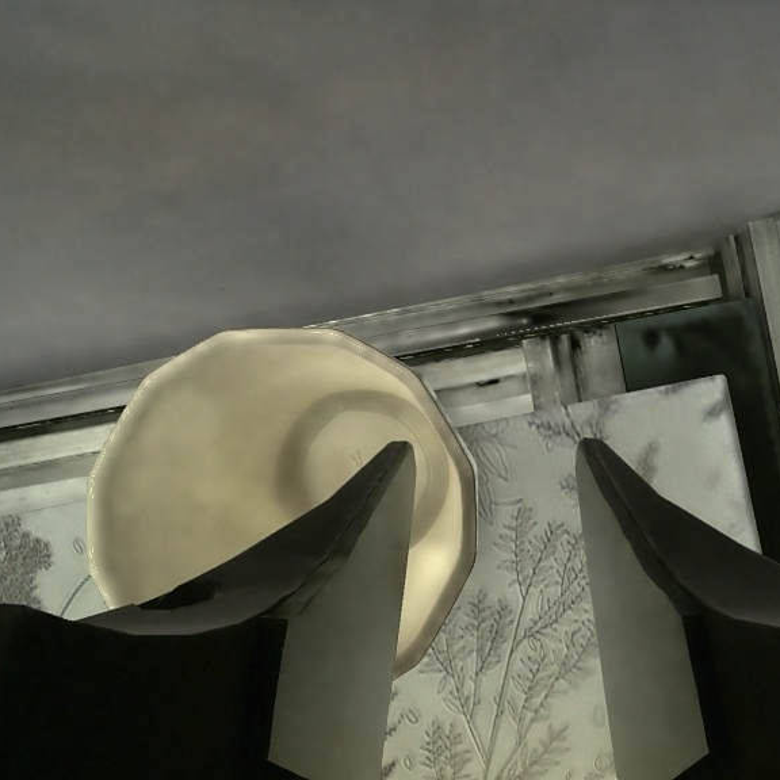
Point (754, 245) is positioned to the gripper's right.
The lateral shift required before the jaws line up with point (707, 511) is 82 mm right.
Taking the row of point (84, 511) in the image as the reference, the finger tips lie above it.
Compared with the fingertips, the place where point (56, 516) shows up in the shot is lower.
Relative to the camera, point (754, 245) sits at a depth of 266 mm.
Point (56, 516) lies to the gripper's left.
